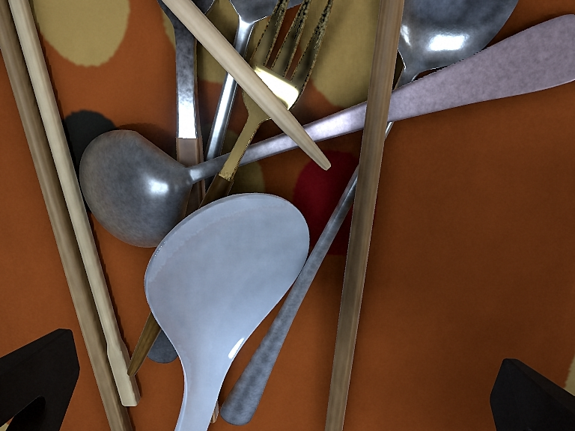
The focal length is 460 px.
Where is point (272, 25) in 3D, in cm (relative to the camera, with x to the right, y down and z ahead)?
(-0.4, -5.2, 12.4)

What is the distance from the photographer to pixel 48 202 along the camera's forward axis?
15.8 cm

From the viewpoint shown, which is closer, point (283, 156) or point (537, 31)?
point (537, 31)

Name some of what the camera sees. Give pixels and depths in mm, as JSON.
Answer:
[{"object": "gold fork", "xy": [277, 82], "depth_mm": 133}, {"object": "silver spoon", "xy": [138, 185], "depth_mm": 141}, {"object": "brown chopstick", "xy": [366, 166], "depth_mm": 137}, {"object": "white spoon", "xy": [244, 248], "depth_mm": 155}, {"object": "pale chopstick", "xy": [117, 355], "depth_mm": 180}]

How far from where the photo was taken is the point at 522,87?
0.429 ft

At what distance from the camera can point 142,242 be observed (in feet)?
0.514

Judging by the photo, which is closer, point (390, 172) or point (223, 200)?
point (223, 200)

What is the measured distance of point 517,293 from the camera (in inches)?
6.40

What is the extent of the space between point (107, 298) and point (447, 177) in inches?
5.13

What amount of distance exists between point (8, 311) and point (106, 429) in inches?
2.66

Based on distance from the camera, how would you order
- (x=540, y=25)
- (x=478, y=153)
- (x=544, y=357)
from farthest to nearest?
1. (x=544, y=357)
2. (x=478, y=153)
3. (x=540, y=25)

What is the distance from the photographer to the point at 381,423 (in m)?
0.189

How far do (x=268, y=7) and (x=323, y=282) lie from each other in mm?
94

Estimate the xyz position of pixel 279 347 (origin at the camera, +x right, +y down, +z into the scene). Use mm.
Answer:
(-3, 51, 177)

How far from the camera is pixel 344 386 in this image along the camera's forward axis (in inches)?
6.77

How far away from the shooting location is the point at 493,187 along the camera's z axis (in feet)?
0.490

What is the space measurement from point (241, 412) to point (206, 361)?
0.124 feet

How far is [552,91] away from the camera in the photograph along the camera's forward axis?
0.451 ft
